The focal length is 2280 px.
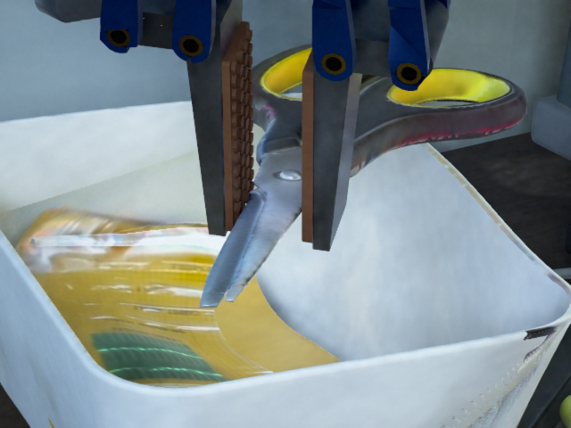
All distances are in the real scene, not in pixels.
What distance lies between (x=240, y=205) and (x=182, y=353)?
6.21 inches

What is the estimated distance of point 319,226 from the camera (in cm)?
58.4

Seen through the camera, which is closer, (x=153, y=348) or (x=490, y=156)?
(x=153, y=348)

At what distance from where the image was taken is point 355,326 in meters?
0.783

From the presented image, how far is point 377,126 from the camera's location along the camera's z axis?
2.105ft

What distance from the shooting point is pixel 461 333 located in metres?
0.723

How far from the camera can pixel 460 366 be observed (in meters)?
0.634

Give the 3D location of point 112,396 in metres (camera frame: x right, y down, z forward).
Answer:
(-0.046, 0.048, 0.601)

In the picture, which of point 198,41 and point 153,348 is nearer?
point 198,41

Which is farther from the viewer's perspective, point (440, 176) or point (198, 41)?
point (440, 176)

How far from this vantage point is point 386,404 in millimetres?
630

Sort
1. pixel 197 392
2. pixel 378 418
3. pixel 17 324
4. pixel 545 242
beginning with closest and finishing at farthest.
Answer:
pixel 197 392 < pixel 378 418 < pixel 17 324 < pixel 545 242

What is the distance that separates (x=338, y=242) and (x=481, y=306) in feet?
0.307

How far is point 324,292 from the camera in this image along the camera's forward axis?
801 millimetres

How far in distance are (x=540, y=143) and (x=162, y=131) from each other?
0.937 feet

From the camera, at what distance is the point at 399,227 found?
0.764 m

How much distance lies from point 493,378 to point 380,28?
5.38 inches

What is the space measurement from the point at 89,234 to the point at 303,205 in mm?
208

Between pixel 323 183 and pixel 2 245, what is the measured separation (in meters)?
0.130

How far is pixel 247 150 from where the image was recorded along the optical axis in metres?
0.591

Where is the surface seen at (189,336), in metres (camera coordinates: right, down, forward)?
(-0.032, 0.041, 0.760)

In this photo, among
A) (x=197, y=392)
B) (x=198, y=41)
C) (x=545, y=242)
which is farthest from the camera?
(x=545, y=242)

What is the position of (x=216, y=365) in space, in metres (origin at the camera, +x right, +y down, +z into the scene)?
(-0.022, 0.049, 0.740)
